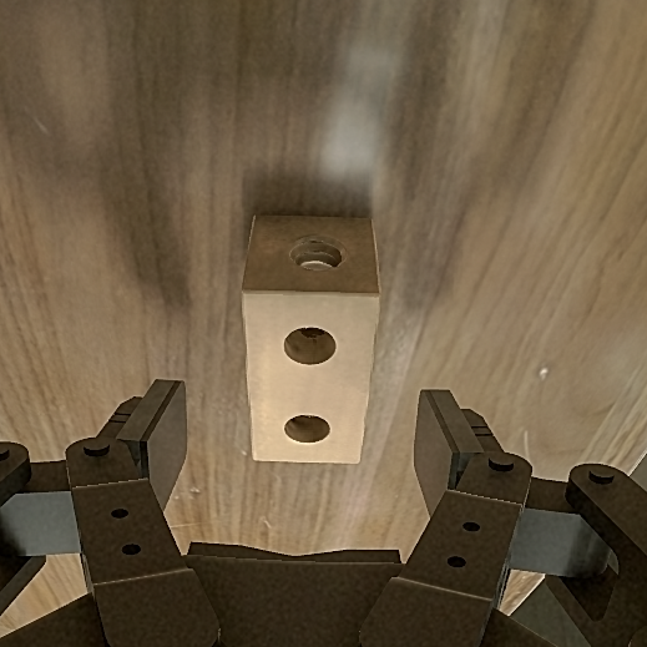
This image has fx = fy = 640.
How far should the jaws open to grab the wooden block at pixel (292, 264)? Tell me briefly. Around 29mm, I'd say.
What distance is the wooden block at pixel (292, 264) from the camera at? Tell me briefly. Estimated at 139mm.
